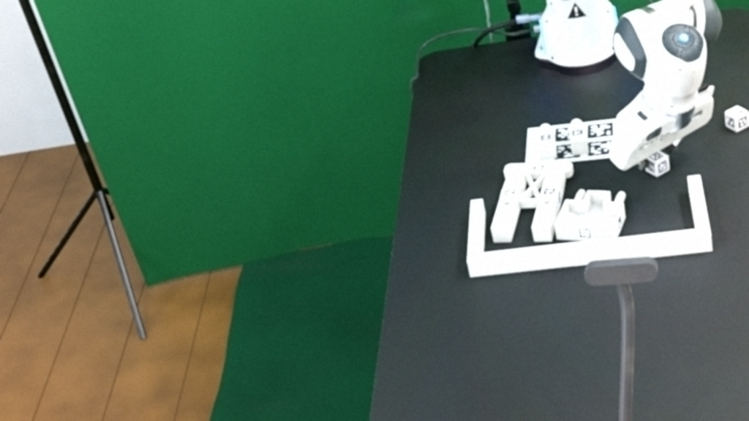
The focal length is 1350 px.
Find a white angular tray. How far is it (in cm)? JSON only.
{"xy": [604, 225], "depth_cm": 224.9}
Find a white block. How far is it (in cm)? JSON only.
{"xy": [543, 147], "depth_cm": 245.6}
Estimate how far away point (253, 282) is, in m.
3.576
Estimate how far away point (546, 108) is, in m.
2.618
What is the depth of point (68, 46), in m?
3.267
